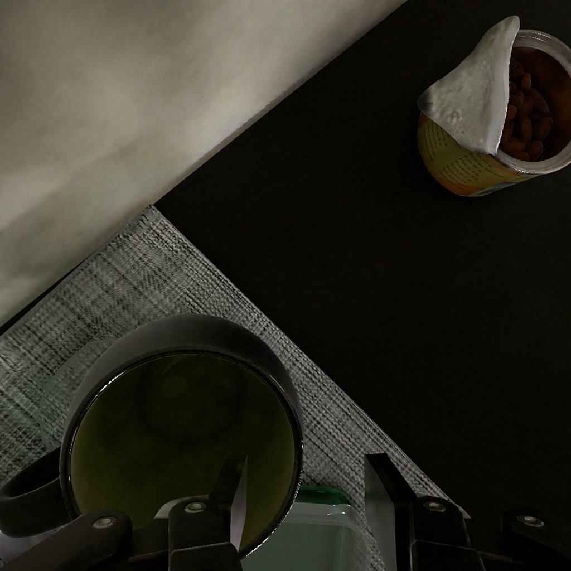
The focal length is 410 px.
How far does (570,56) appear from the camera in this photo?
0.814ft

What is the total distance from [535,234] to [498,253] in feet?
0.12

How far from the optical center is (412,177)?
0.963 feet

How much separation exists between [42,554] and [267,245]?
0.697 feet

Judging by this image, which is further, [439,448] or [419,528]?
[439,448]

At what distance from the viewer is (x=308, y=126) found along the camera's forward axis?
0.919 feet

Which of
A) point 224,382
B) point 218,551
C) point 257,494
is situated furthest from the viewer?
point 224,382

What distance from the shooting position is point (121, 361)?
5.93 inches

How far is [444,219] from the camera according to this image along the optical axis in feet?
0.98

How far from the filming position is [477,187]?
0.28 meters

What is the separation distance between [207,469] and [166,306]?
10.0 cm

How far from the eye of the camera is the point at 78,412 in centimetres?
14.4

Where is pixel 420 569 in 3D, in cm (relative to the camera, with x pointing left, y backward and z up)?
(-2.2, -6.7, -4.6)

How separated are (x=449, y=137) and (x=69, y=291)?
25.3 cm

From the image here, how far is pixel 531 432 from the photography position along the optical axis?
306mm

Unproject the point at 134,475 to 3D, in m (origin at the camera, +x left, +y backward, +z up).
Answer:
(0.081, -0.219, -0.101)
